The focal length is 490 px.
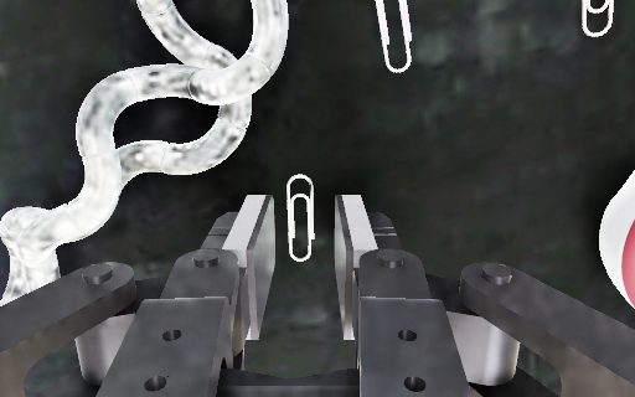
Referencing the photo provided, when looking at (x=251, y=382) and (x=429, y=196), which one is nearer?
(x=251, y=382)

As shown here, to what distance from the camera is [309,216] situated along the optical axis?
0.146 meters

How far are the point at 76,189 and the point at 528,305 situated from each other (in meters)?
0.126

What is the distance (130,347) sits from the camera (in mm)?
61

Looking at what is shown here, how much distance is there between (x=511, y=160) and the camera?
0.464ft

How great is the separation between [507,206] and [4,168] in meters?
0.149

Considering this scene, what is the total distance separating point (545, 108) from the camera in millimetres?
136

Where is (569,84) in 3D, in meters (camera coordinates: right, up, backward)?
(0.069, 0.031, -0.134)

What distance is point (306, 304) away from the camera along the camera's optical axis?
158 millimetres

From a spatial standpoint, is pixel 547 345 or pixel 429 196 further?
pixel 429 196

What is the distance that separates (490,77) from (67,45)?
0.115 metres

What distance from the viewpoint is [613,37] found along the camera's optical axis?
130mm

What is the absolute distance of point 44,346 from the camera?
0.073 m

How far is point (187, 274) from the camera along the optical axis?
8.8 centimetres

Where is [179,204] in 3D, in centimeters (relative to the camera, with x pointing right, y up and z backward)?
(-4.1, -0.2, -14.6)

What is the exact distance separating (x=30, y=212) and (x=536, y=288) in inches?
4.80
